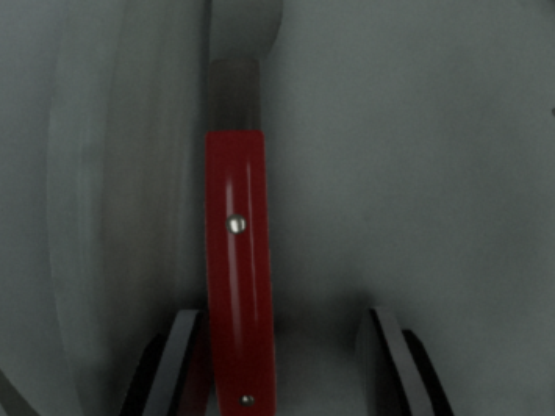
In camera coordinates, point x=164, y=61 has a depth of 6.8 centimeters.
In this image, the depth of the red handled knife located at x=227, y=216 is roughly 6.8 centimeters.
Measured in 3D, the distance from the red handled knife located at x=227, y=216 to point x=164, y=61 is 4.0 centimeters.
Measured from the camera, point x=413, y=204 is 8.0 centimeters away.
From where the picture was taken, point x=458, y=304 is about 8.5 centimeters away.
In camera coordinates, point x=494, y=263 has a depth of 8.3 centimeters.
